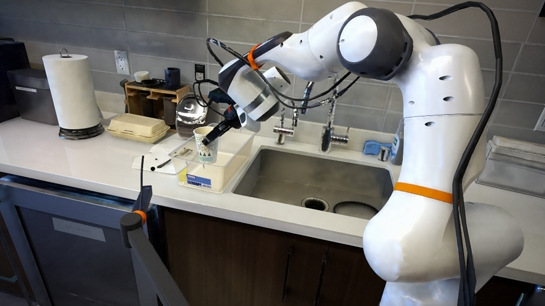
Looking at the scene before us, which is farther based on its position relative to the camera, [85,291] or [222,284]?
[85,291]

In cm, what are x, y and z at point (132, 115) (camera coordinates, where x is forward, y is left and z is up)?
(134.6, 62.7, 17.0)

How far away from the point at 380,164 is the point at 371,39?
91.0 centimetres

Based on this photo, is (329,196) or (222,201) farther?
(329,196)

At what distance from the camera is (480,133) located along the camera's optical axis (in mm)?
401

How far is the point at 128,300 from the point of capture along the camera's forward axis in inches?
45.80

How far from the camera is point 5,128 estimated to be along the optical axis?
4.255ft

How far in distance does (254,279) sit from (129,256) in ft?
1.461

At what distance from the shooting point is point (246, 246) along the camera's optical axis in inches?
38.69

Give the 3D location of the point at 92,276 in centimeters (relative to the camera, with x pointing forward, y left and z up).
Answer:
(114.8, 68.5, -47.2)

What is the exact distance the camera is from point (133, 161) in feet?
3.681

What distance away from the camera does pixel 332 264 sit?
93.5 centimetres

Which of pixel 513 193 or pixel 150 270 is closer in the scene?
pixel 150 270

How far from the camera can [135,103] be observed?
1430mm

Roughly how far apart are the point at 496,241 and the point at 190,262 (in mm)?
926

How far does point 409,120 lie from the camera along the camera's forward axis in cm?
46.0

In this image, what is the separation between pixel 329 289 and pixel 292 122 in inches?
26.51
